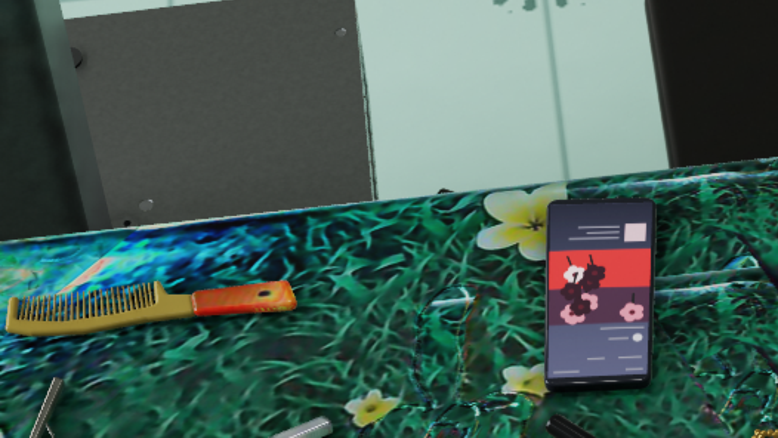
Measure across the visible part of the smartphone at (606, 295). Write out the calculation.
Physical size: about 7.3 cm
Edge pixels: (545, 294), (653, 296)
Apparent size = sqrt((653 - 545)^2 + (296 - 294)^2) = 108 px
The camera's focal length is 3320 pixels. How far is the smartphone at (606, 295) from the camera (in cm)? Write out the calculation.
Distance from the camera = focal length * physical size / apparent size = 3320 * 7.3 / 108 = 224.4 cm
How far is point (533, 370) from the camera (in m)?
2.20
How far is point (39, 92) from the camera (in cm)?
243.0
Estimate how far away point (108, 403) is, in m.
2.20
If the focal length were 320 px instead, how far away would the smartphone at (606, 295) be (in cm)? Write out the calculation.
Distance from the camera = focal length * physical size / apparent size = 320 * 7.3 / 108 = 21.6 cm
